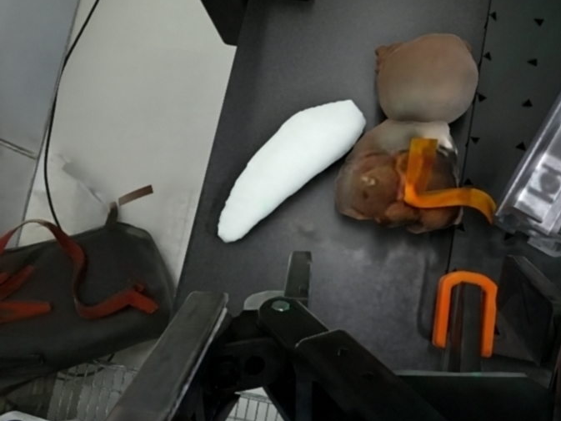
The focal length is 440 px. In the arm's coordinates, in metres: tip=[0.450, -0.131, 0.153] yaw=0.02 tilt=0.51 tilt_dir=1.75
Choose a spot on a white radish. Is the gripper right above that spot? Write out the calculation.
White radish: at (304, 132)
Where the gripper would land: (388, 274)
Gap right in the picture ~ -0.047 m
Gap up in the picture ~ 0.076 m
Picture right, in the arm's axes = (cos(yaw), sin(yaw)) = (cos(0.02), sin(0.02)) = (1.000, 0.020)
Picture up, in the arm's axes = (-sin(yaw), cos(yaw)) = (-0.020, 1.000)
Move = gap right * picture right + gap up * picture up = -0.047 * (1.000, 0.020) + 0.076 * (-0.020, 1.000) = (-0.049, 0.075) m
Target = tip + move = (0.450, -0.131) + (-0.049, 0.075) = (0.401, -0.056) m
Distance to move = sqrt((-0.049)**2 + 0.075**2) = 0.090 m
Lined up (within 0.02 m)? 0.090 >= 0.02, so no
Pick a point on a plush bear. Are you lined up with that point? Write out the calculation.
Plush bear: at (394, 163)
Where the gripper would land: (388, 274)
Gap right in the picture ~ 0.001 m
Gap up in the picture ~ 0.056 m
Picture right, in the arm's axes = (cos(yaw), sin(yaw)) = (cos(0.02), sin(0.02)) = (1.000, 0.020)
Picture up, in the arm's axes = (-sin(yaw), cos(yaw)) = (-0.020, 1.000)
Move = gap right * picture right + gap up * picture up = 0.001 * (1.000, 0.020) + 0.056 * (-0.020, 1.000) = (0.000, 0.056) m
Target = tip + move = (0.450, -0.131) + (0.000, 0.056) = (0.450, -0.075) m
Distance to move = sqrt(0.000**2 + 0.056**2) = 0.056 m
Lined up (within 0.02 m)? 0.056 >= 0.02, so no
